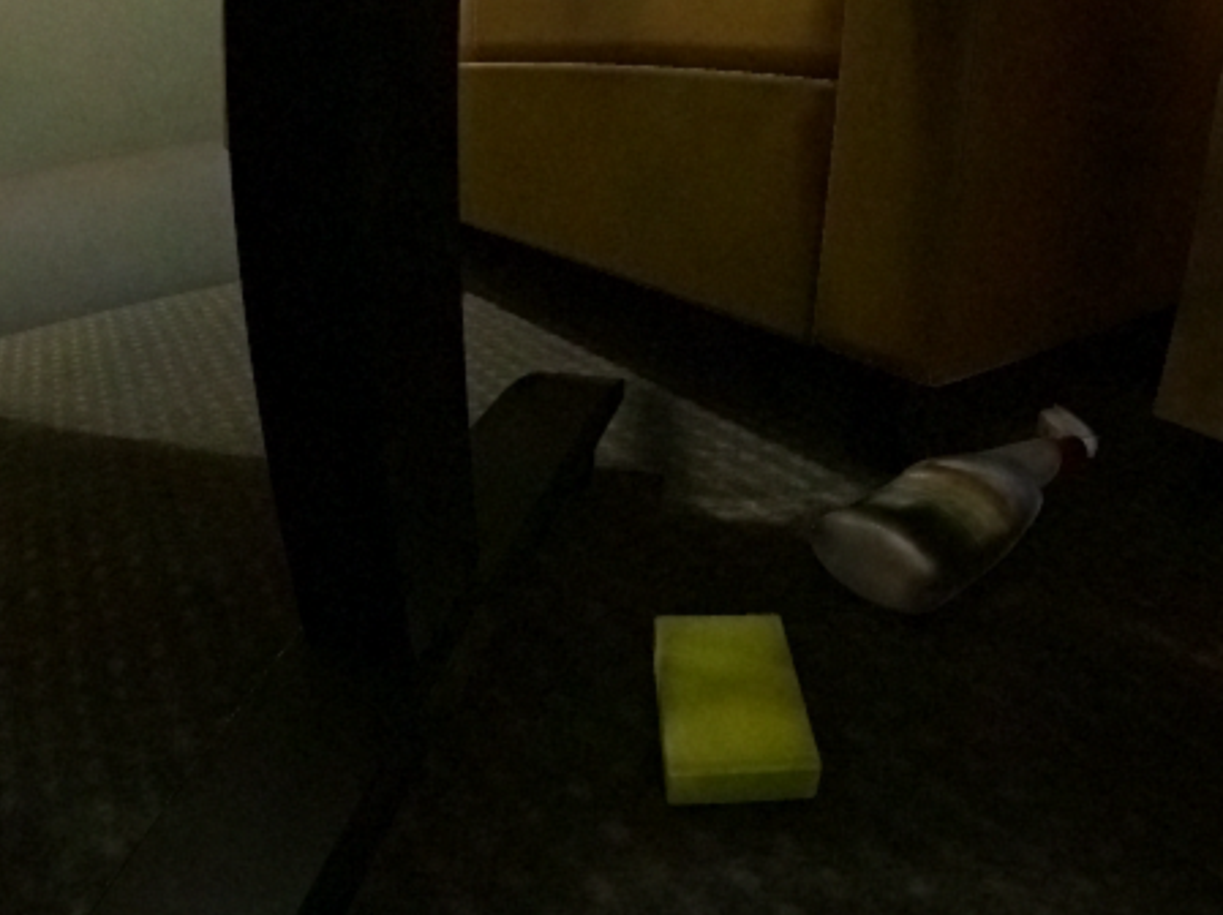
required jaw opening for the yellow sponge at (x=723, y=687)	6.8 cm.
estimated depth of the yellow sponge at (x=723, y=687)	40.8 cm.
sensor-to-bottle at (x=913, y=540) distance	48.4 cm.
